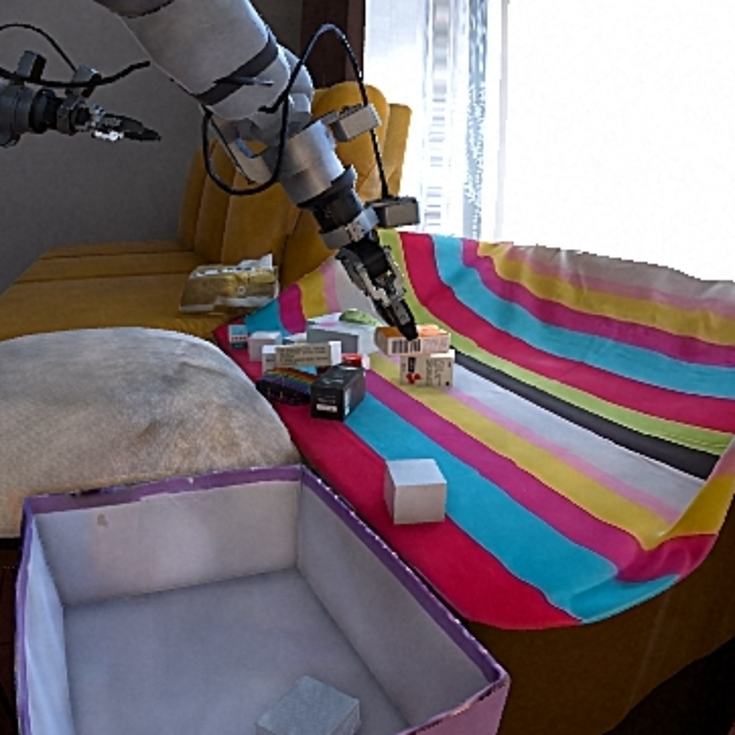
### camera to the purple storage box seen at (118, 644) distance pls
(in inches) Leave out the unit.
17.4

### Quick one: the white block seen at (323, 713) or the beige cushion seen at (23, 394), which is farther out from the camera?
beige cushion

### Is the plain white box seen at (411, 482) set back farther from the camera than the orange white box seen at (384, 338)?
No.

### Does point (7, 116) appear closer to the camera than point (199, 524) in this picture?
No.

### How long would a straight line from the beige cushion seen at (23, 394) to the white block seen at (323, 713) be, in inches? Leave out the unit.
15.0

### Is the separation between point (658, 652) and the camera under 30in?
Yes.

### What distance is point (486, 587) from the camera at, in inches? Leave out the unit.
14.8

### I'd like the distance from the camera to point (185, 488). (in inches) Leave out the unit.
19.9

